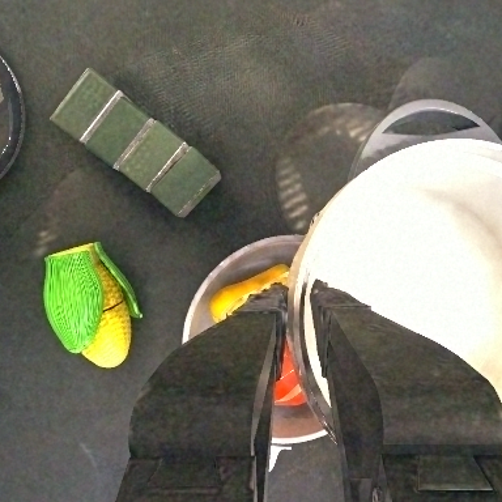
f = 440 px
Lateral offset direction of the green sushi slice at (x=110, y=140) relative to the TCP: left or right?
left
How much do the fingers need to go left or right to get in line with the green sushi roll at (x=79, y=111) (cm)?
12.0 to the left
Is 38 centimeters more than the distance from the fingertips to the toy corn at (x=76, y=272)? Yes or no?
yes
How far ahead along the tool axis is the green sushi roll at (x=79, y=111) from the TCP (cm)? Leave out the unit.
13.3
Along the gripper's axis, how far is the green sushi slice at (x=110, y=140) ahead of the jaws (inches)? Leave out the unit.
5.0
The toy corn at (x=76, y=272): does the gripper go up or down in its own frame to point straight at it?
down
